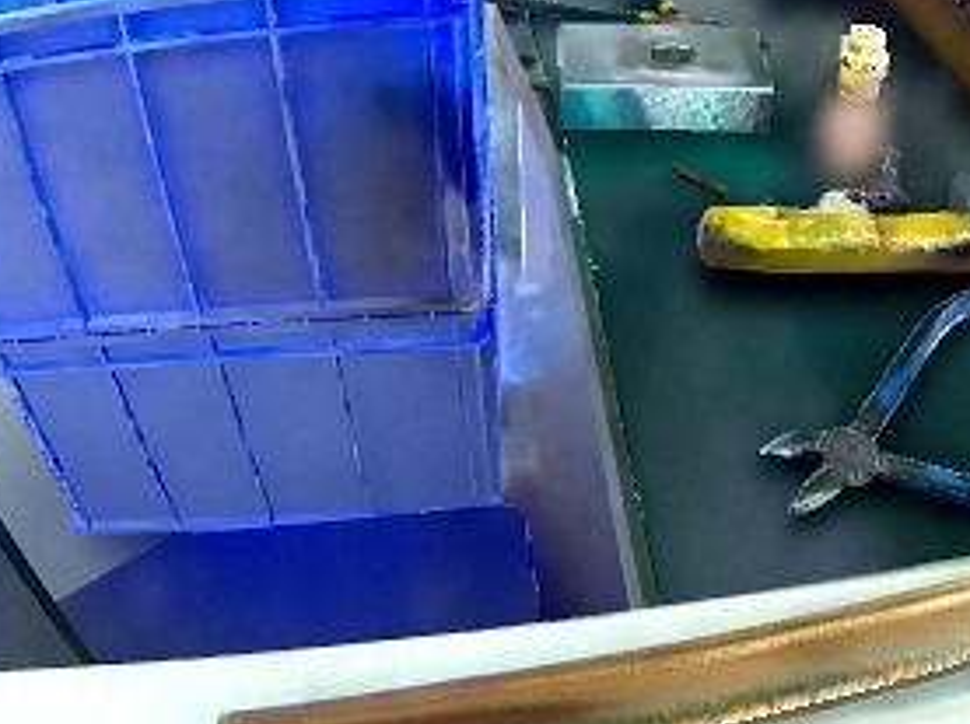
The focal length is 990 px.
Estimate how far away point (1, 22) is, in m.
0.677
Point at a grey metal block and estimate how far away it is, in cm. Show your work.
Location: (614, 71)
Opposite edges: (560, 78), (769, 78)
Size in pixels = 769 - 560 = 209 px
True size ≈ 10.2 cm
Distance from the camera = focal length * true size / size in pixels = 990 * 10.2 / 209 = 48.3 cm
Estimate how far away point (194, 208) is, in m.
0.853
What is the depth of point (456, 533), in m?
0.869
